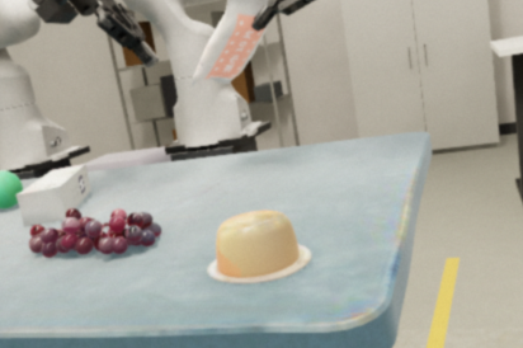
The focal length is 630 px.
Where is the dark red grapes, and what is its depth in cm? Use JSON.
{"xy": [78, 230], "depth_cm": 68.7}
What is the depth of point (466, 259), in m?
2.44
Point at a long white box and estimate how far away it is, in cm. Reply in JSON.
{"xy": [48, 196], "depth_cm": 87.4}
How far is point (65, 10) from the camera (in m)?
1.00
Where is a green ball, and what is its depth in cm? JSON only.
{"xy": [3, 182], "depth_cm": 101.4}
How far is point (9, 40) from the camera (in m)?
1.43
